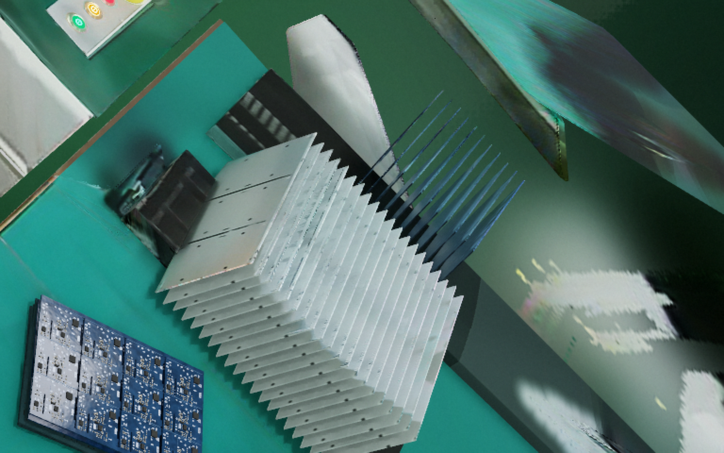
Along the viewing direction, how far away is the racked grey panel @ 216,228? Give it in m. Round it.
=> 1.8
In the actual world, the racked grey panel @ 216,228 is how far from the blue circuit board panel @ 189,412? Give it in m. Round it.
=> 0.2
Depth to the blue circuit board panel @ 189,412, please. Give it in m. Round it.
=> 1.7
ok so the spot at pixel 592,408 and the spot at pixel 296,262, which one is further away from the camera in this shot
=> spot at pixel 592,408
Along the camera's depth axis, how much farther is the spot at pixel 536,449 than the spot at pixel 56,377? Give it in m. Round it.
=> 0.5
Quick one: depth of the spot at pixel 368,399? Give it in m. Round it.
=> 1.8
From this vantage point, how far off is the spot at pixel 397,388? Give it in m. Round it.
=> 1.8
